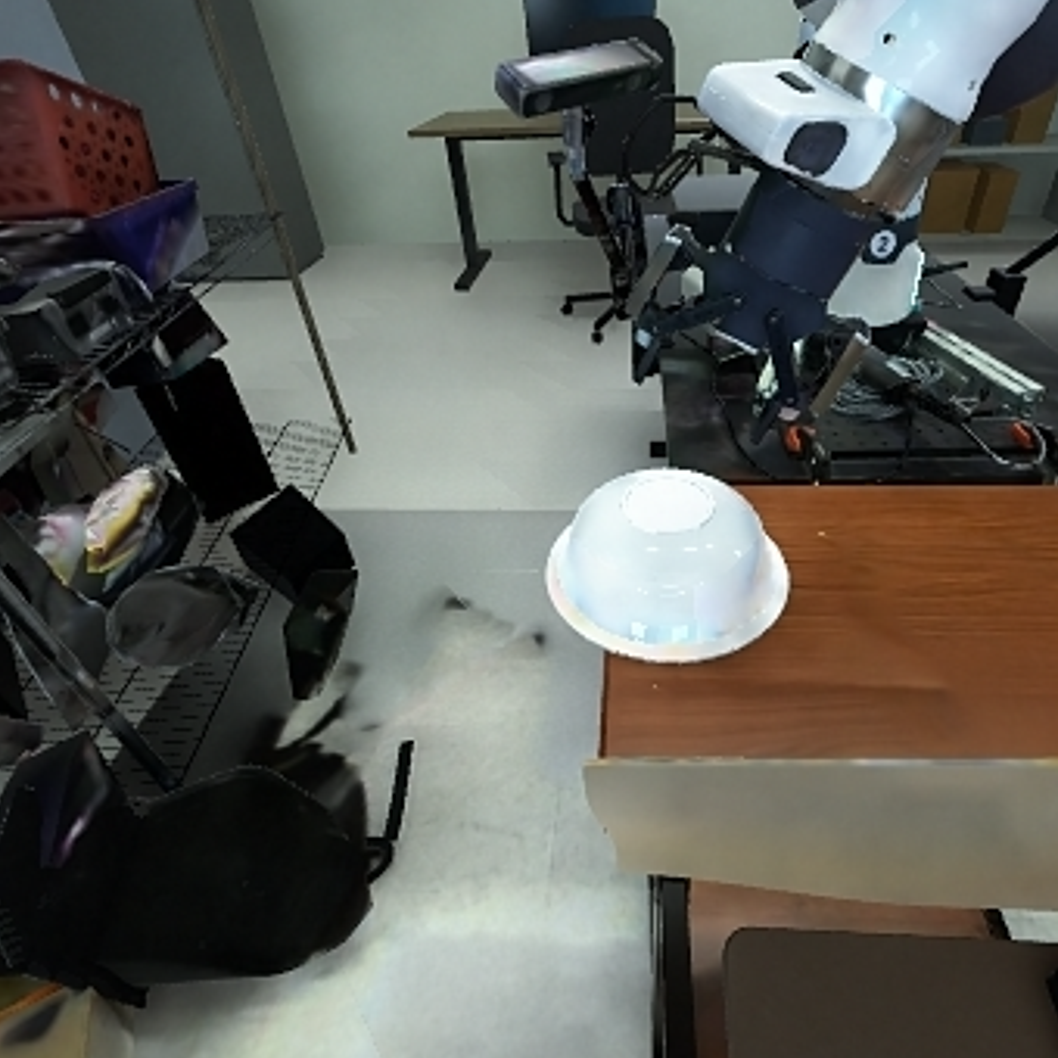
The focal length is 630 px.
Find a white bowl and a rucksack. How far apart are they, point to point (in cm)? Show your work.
White bowl: pixel (651, 577), depth ~ 46.2 cm
Rucksack: pixel (213, 910), depth ~ 87.8 cm
Gap across the image ~ 77.7 cm
Depth gap = 87.8 - 46.2 = 41.6 cm
Distance = sqrt(gap across the image**2 + depth gap**2) = sqrt(77.7**2 + 41.6**2) = 88.1 cm
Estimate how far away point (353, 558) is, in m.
1.64
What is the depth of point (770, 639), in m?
0.48
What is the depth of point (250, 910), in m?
0.91
